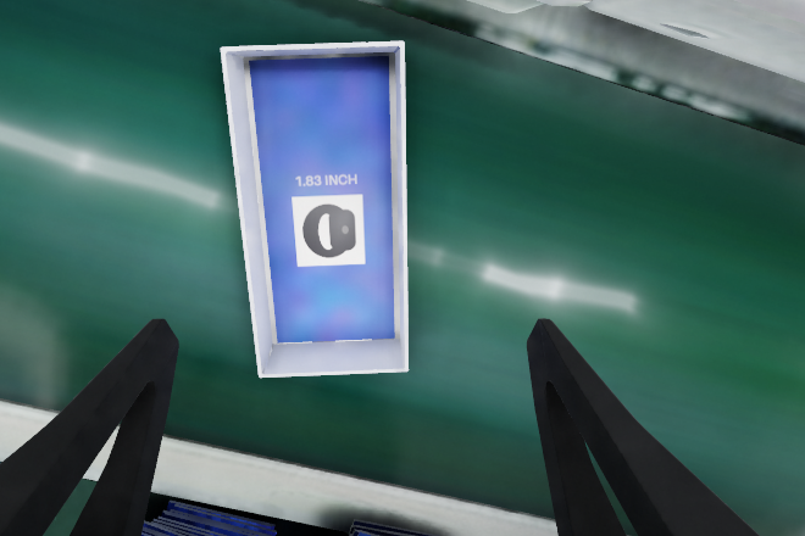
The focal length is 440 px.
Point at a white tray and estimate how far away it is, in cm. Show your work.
Location: (392, 362)
Edges: (312, 44), (323, 374)
Span in the image = sqrt((323 - 312)^2 + (374 - 44)^2) = 330 px
Physical span: about 15.0 cm
Depth = focal length * physical span / span in the image = 440 * 15.0 / 330 = 20.0 cm
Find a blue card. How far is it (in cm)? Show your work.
Location: (325, 200)
Edges: (318, 58), (328, 340)
Span in the image = sqrt((328 - 318)^2 + (340 - 58)^2) = 282 px
Physical span: about 13.6 cm
Depth = focal length * physical span / span in the image = 440 * 13.6 / 282 = 21.2 cm
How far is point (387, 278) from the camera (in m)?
0.215
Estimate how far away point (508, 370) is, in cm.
23.6
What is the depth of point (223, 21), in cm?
18.7
